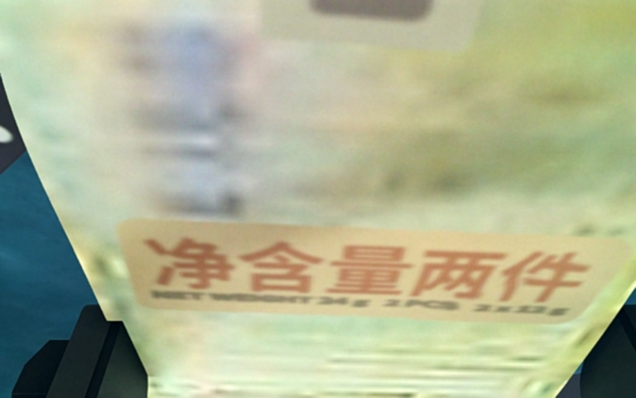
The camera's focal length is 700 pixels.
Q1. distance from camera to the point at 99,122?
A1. 2.7 inches.

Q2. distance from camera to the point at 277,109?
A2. 2.7 inches.

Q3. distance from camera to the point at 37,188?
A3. 9.0 inches.

